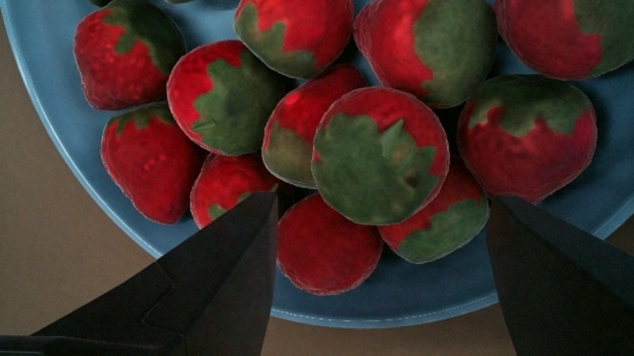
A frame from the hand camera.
* **estimated width of the strawberry at (377, 129):** 3.1 cm.
* **depth reading for the strawberry at (377, 129):** 12.3 cm.
